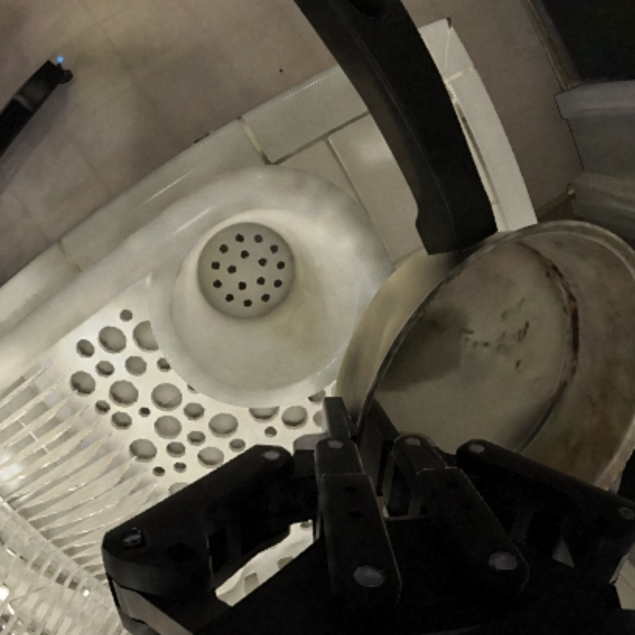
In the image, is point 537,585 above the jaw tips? no
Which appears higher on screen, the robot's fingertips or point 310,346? point 310,346
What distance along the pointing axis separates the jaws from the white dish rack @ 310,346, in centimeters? 9.6 centimeters
